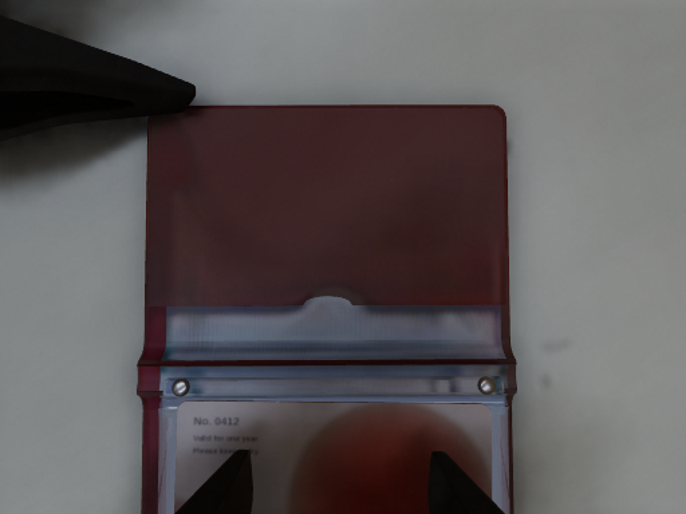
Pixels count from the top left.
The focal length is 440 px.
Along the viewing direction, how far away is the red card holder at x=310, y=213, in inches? 5.1 inches
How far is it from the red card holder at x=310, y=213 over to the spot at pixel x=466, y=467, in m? 0.083 metres
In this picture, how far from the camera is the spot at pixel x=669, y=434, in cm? 13.1 centimetres
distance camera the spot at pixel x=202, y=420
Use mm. 119 millimetres
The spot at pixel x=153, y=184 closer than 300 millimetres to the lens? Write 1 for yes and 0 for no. 1
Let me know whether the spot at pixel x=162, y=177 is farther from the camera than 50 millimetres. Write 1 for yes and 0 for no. 1
